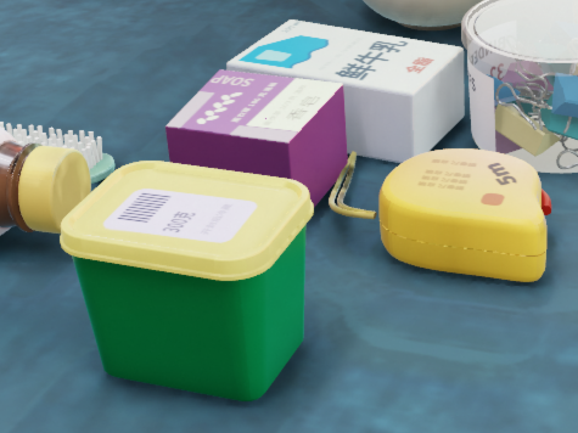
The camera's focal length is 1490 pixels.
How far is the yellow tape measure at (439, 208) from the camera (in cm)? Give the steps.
Real span ≈ 7.5 cm
Edges: (379, 202), (546, 220)
Apparent span = √((546 − 379)² + (220 − 202)²) = 168 px
Distance = focal length × real span / apparent span = 1490 × 7.5 / 168 = 66.5 cm
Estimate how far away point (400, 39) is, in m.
0.782
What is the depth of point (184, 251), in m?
0.547
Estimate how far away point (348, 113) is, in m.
0.748
